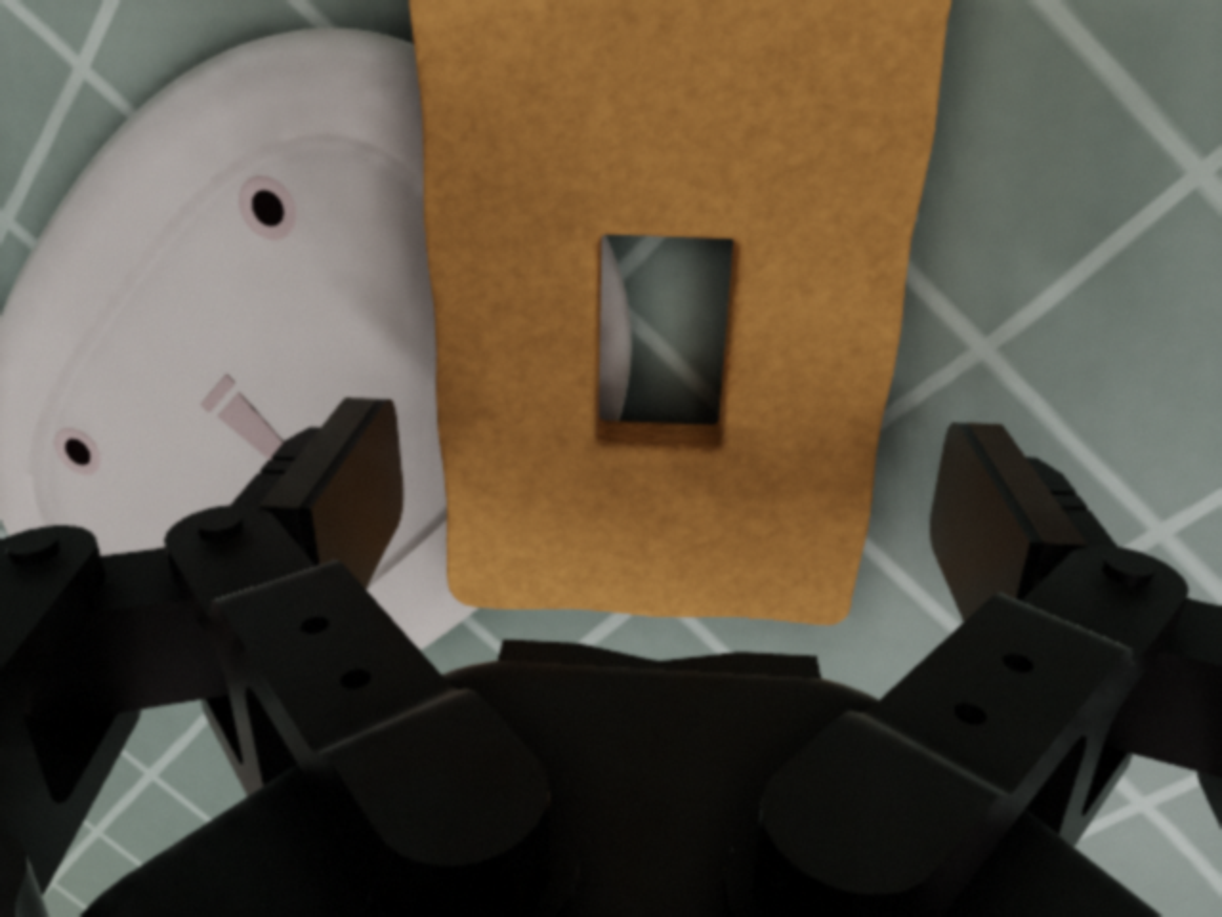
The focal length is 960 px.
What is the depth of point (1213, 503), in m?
0.158
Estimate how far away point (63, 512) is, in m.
0.214
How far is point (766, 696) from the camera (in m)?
0.087
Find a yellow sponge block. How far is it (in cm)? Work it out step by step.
Pixel: (522, 94)
Opposite edges: (433, 312), (903, 312)
Size in the image = 903 - 433 = 470 px
True size ~ 7.2 cm
Distance = focal length * true size / size in the image = 960 * 7.2 / 470 = 14.7 cm
